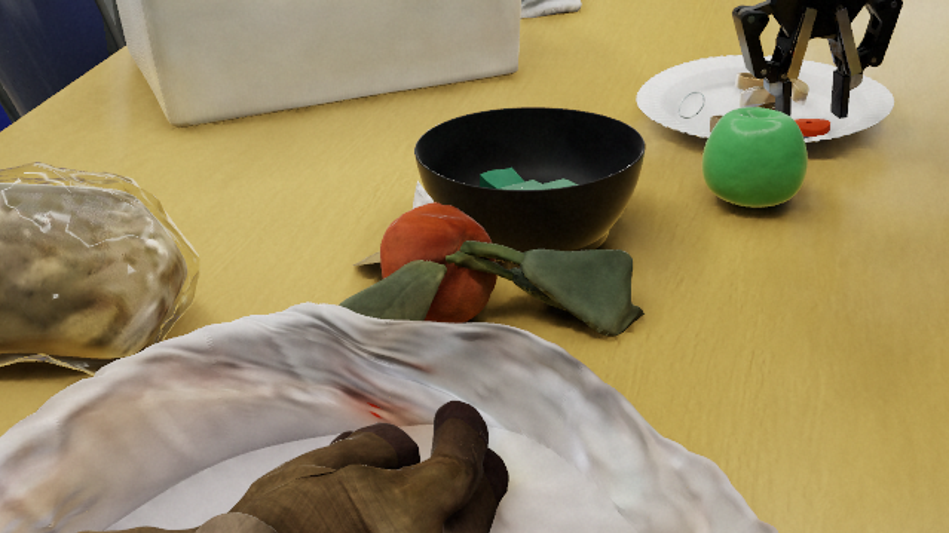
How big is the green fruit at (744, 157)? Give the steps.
Real size ≈ 7.8 cm
Endpoints: (702, 157), (807, 157)
Size in the image = 807 − 702 = 105 px
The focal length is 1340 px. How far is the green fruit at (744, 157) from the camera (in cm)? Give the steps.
Distance from the camera = focal length × real size ÷ size in the image = 1340 × 7.8 ÷ 105 = 99.5 cm
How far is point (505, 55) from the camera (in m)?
1.331
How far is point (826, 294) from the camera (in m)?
0.913
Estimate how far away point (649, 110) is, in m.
1.198
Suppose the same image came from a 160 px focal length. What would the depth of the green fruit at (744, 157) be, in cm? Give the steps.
Distance from the camera = focal length × real size ÷ size in the image = 160 × 7.8 ÷ 105 = 11.9 cm
